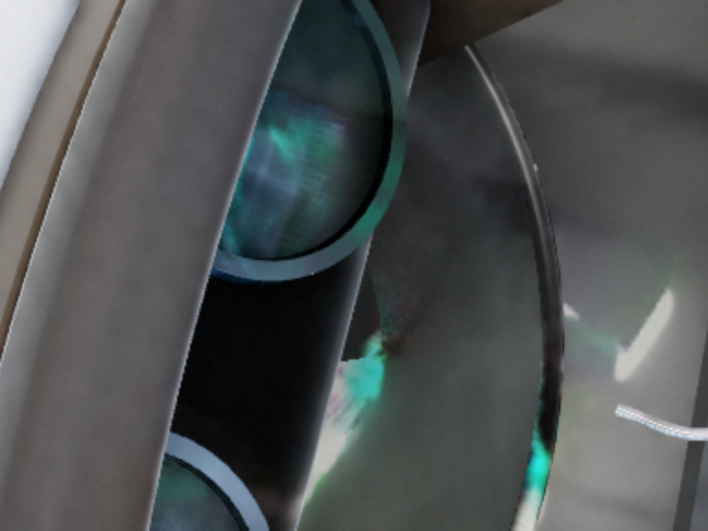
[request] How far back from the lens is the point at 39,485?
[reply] 88 mm
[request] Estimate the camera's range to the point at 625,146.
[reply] 250 mm
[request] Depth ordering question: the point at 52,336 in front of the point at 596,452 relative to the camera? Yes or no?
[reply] yes
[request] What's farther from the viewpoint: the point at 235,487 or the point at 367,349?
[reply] the point at 367,349
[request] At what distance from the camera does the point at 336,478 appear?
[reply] 220 mm
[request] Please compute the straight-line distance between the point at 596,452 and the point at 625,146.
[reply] 63 mm
